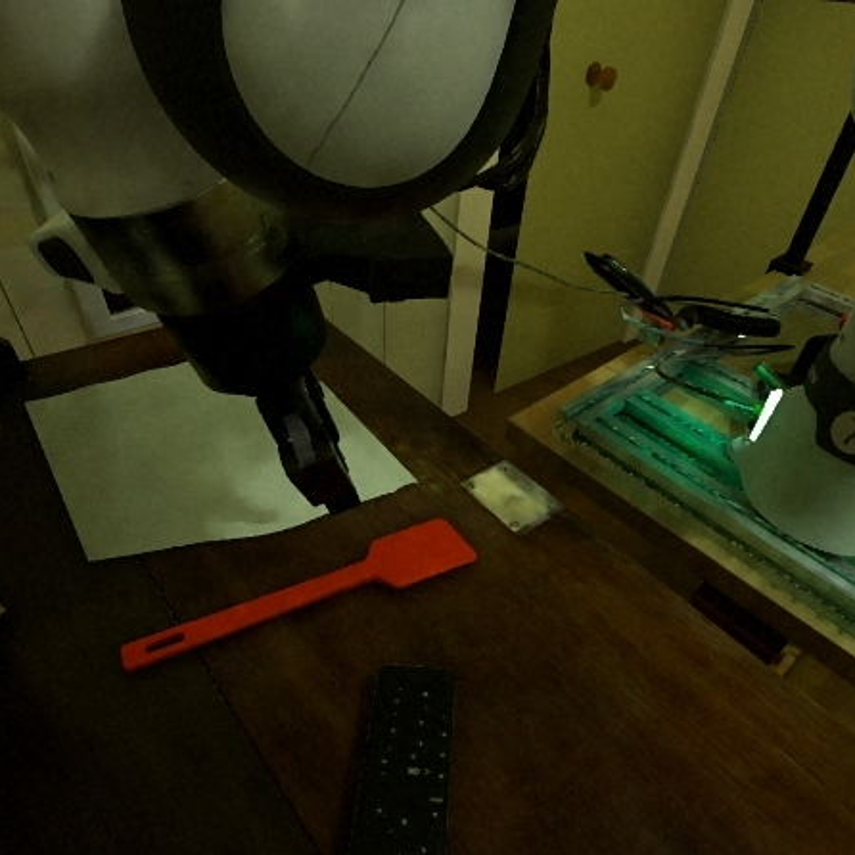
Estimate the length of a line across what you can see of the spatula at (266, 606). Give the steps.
True size ≈ 26.3 cm
Edges: (122, 657), (461, 538)
Size in pixels = sqrt((461 - 122)^2 + (657 - 538)^2) = 359 px
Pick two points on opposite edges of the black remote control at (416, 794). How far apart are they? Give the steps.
True size ≈ 5.2 cm
Edges: (358, 791), (448, 797)
Size in pixels = sqrt((448 - 358)^2 + (797 - 791)^2) = 90 px
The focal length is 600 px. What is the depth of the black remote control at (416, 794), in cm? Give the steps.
Distance = focal length * true size / size in pixels = 600 * 5.2 / 90 = 34.7 cm
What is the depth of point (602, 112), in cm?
162.2
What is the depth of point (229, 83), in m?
0.133
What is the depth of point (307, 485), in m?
0.326
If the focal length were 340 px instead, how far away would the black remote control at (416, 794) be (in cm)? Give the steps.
Distance = focal length * true size / size in pixels = 340 * 5.2 / 90 = 19.6 cm
